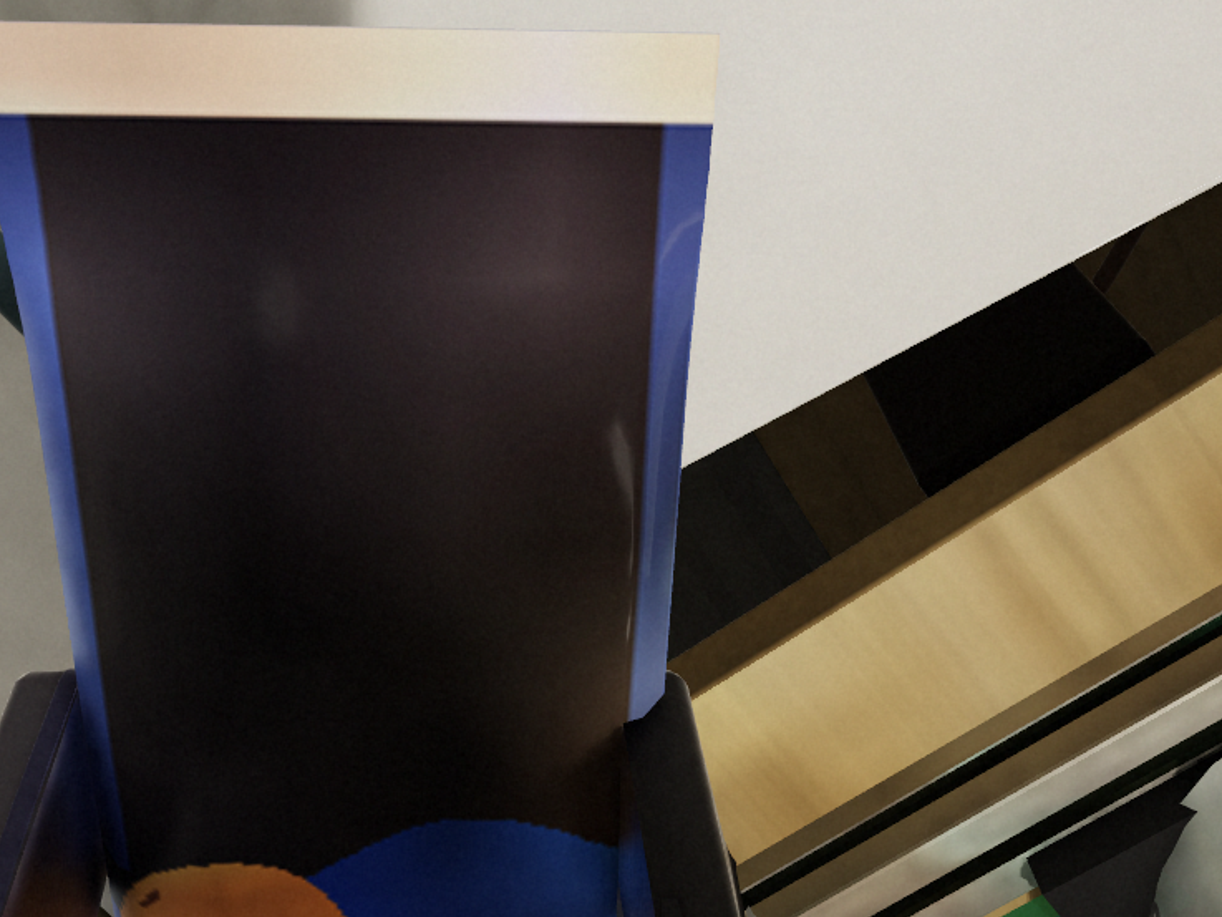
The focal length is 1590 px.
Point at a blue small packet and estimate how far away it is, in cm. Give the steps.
Location: (473, 367)
Opposite edges: (51, 515), (676, 525)
Size in the image = √((676 - 51)² + (525 - 515)²) = 625 px
True size ≈ 4.8 cm
Depth = focal length · true size / size in the image = 1590 · 4.8 / 625 = 12.2 cm
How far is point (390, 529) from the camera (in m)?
0.121
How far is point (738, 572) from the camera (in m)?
1.341
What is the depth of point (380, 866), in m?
0.137
